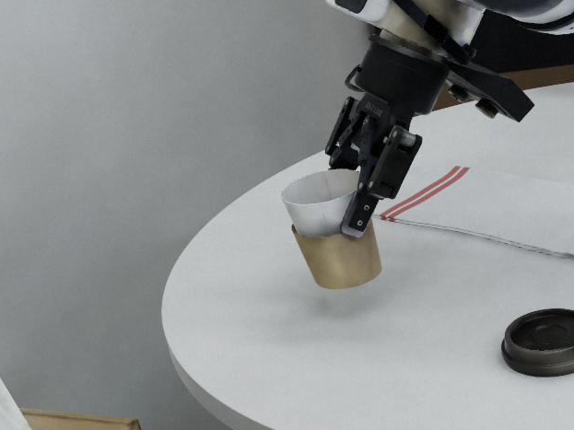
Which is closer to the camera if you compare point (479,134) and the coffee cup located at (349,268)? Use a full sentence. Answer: In this photo, of point (479,134) and the coffee cup located at (349,268), the one closer to the camera is the coffee cup located at (349,268).
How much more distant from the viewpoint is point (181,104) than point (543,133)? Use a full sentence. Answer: The extra depth of point (181,104) over point (543,133) is 0.35 m.
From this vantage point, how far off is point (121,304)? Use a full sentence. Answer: From where the picture was taken, point (121,304) is about 1.55 m away.
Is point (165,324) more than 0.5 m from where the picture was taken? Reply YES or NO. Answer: YES
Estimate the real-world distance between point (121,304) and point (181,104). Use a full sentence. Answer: Taking depth into account, point (121,304) and point (181,104) are 0.35 m apart.
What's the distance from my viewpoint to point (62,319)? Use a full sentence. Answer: From the viewpoint of this photo, point (62,319) is 1.43 m away.
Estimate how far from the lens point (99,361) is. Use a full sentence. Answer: The camera is separated from point (99,361) by 1.50 m.
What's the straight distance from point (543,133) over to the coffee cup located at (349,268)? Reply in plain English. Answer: Straight-line distance, point (543,133) to the coffee cup located at (349,268): 0.51 m.
